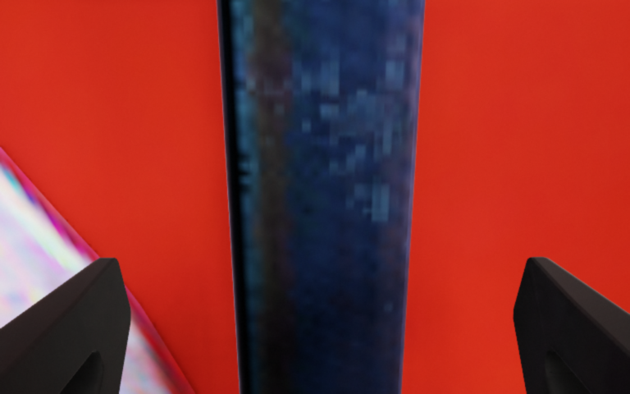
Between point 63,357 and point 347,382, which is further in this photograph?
point 347,382

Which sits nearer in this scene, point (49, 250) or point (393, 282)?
point (393, 282)

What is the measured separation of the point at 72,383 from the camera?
0.301 ft

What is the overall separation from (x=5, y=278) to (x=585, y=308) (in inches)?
6.78

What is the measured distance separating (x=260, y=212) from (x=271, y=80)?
0.024m

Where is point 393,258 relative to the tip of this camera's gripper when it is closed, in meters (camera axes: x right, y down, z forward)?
(0.013, -0.003, 0.009)

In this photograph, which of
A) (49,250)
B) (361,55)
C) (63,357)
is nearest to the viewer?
(63,357)

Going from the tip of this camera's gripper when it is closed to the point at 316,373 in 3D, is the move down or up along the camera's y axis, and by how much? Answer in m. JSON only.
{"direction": "down", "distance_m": 0.020}

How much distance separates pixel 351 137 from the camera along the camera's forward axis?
0.343 ft

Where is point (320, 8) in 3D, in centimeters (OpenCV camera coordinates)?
(0.1, -3.0, 9.7)

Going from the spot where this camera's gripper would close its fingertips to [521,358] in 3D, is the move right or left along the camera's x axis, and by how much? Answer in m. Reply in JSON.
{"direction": "right", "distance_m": 0.033}

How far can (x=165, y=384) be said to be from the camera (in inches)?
8.15

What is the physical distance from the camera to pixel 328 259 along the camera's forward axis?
11.3 cm

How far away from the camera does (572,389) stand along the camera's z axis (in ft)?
0.300

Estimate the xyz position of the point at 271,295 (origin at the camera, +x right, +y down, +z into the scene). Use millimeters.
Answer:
(-8, 19, 116)

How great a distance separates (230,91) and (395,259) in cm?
4.2

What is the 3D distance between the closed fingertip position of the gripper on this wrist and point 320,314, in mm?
15

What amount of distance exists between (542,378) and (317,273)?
0.138 ft

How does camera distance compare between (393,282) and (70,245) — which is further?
(70,245)

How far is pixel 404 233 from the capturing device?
0.112 metres

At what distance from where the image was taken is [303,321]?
0.118 meters

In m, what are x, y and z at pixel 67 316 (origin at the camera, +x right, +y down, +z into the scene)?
(-0.032, 0.015, 0.080)

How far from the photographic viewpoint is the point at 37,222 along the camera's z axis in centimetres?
18.5

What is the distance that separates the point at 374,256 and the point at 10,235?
12.6cm

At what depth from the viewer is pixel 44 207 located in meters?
0.185

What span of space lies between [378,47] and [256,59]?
0.065 feet

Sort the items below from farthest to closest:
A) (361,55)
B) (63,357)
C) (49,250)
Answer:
(49,250) > (361,55) > (63,357)
